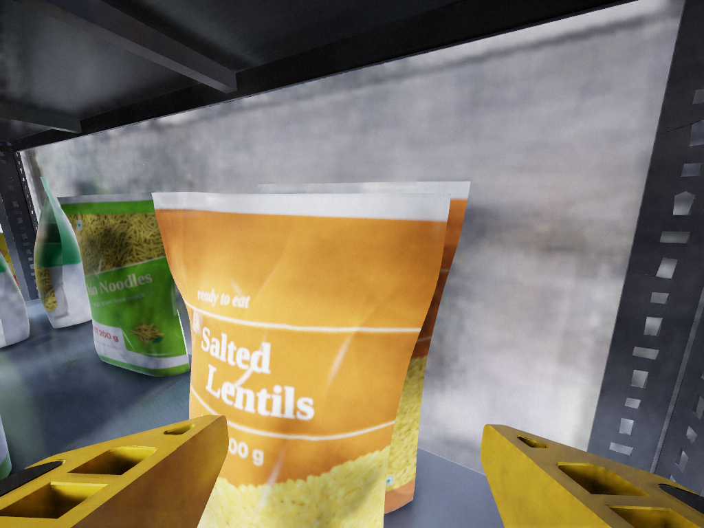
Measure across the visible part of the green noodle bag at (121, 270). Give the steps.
Actual size ≈ 25.3 cm
Endpoints: (111, 194), (135, 371)
Size in the image = √((135 − 111)² + (371 − 194)²) = 179 px
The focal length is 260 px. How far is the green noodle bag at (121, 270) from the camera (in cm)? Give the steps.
Depth = focal length × actual size ÷ size in the image = 260 × 25.3 ÷ 179 = 36.7 cm
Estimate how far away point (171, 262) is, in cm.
16.5
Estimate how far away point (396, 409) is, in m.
0.116
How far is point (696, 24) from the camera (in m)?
0.137
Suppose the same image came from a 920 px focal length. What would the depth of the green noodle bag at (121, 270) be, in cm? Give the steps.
Depth = focal length × actual size ÷ size in the image = 920 × 25.3 ÷ 179 = 130.0 cm
